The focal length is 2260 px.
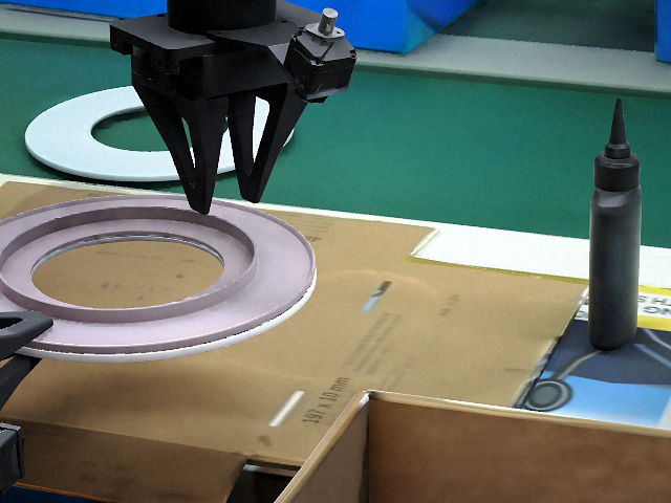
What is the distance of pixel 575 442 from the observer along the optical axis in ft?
3.631

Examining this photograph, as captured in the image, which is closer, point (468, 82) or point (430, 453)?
point (430, 453)

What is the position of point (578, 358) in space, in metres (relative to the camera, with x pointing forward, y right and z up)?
(1.302, 0.139, -0.062)

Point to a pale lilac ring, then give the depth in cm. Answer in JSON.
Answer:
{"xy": [229, 309], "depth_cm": 113.8}

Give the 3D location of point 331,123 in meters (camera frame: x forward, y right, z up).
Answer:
(1.693, -0.003, 0.096)

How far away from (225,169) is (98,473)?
0.429m

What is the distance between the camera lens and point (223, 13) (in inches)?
45.09

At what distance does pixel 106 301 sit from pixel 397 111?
403mm

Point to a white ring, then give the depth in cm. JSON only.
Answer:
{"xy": [59, 140], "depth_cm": 164.4}

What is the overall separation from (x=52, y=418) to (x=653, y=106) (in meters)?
0.644

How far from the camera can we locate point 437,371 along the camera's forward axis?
128.3 cm

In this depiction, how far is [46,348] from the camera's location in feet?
3.619

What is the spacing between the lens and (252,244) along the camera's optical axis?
1.197 m

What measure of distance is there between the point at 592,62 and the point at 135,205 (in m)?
0.635

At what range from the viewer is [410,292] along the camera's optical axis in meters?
1.383

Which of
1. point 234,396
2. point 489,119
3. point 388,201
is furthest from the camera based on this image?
point 489,119

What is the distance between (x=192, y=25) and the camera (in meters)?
1.151

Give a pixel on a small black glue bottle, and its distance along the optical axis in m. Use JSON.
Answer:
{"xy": [617, 301], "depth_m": 1.295}

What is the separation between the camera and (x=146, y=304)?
137.7 cm

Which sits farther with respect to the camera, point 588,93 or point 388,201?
point 588,93
